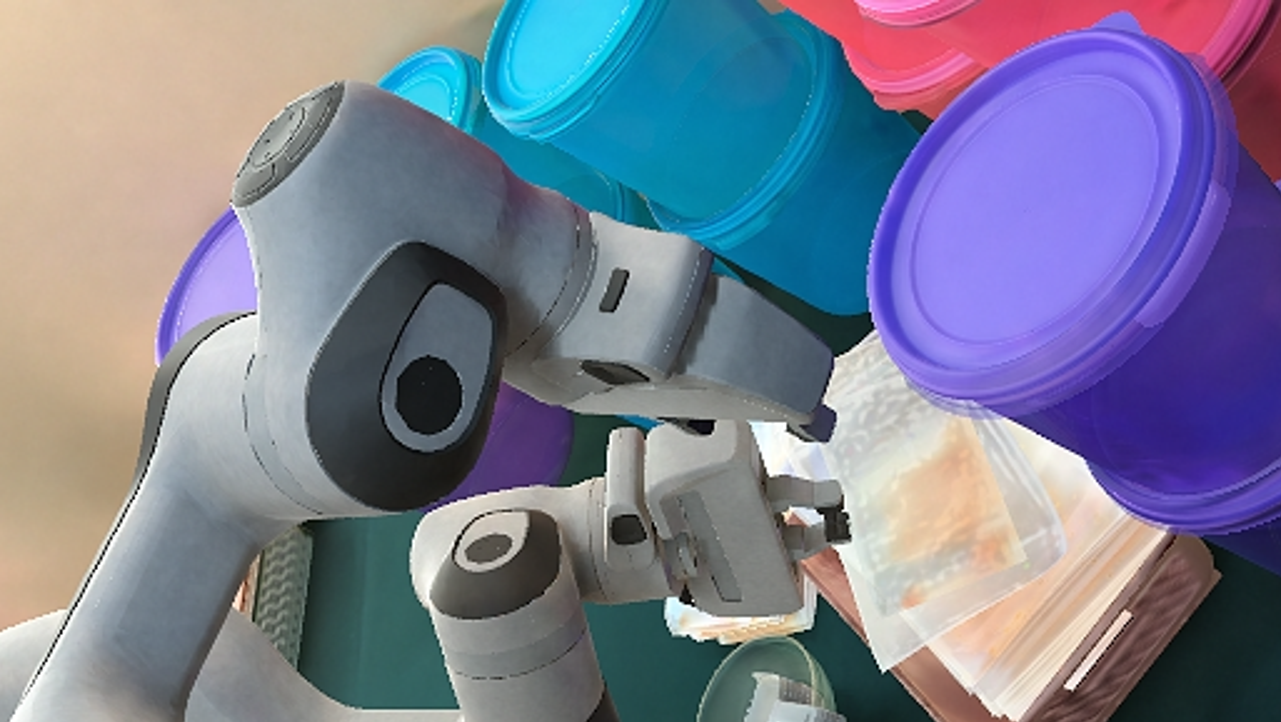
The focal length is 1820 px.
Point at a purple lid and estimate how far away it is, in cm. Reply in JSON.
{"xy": [957, 273], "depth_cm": 95.7}
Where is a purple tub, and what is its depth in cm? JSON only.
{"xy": [1192, 390], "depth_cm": 92.0}
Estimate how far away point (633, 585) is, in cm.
122.4
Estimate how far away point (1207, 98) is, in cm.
87.8
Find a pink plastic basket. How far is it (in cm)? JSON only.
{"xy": [1172, 590], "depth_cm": 117.5}
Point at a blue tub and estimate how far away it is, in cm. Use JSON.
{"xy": [732, 111], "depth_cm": 139.3}
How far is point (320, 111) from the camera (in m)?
0.747
